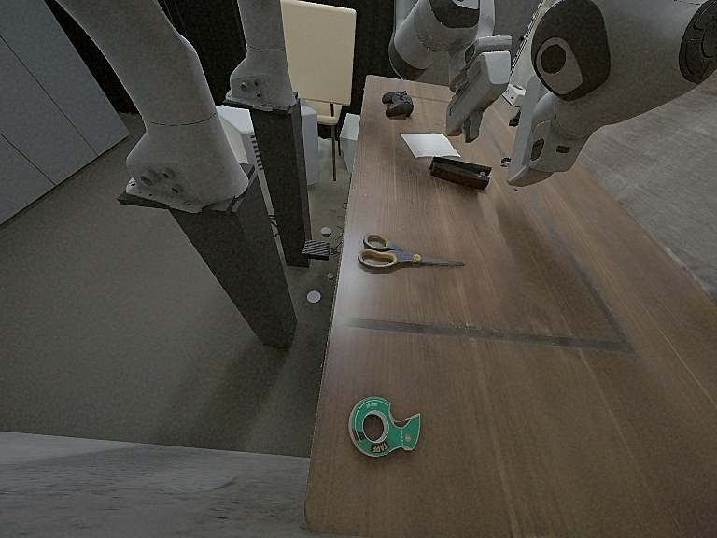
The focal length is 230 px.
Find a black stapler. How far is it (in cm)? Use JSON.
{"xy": [456, 176], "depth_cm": 59.1}
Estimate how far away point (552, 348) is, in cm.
35.9
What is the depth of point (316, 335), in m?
1.21
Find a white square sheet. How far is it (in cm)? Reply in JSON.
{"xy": [438, 147], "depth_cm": 72.3}
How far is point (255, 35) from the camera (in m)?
0.63
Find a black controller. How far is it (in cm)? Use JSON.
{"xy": [400, 99], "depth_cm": 81.6}
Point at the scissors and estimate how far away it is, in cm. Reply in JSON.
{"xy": [403, 256], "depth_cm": 42.6}
